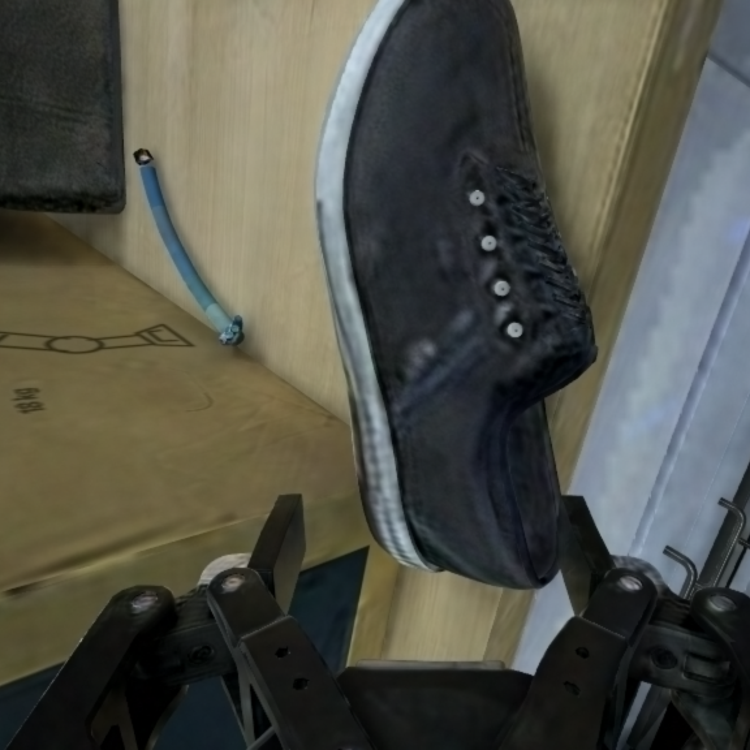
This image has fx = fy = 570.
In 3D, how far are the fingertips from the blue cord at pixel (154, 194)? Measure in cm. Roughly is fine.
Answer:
Approx. 42 centimeters
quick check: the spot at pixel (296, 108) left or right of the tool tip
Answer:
Left
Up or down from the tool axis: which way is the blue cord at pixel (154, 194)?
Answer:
Up
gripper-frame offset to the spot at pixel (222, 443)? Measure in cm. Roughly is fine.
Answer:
Left by 11 centimeters, then down by 3 centimeters, then forward by 10 centimeters
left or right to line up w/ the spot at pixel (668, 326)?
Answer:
Right
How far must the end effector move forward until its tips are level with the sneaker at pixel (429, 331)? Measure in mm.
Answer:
Approx. 31 millimeters
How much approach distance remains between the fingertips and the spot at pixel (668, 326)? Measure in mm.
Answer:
Approx. 143 millimeters
